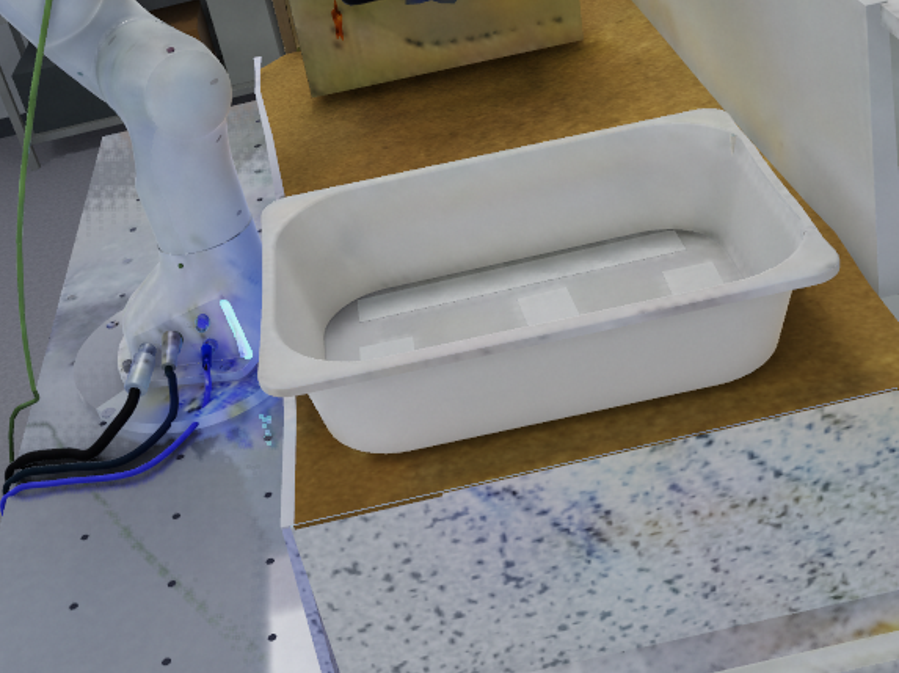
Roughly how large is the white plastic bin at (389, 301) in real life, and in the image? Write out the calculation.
True size ≈ 41.4 cm
Opposite edges: (260, 342), (813, 224)
Size in pixels = √((813 - 260)² + (342 - 224)²) = 565 px
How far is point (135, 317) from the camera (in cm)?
140.7
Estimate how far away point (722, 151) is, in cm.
103.9
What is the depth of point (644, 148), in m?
1.073
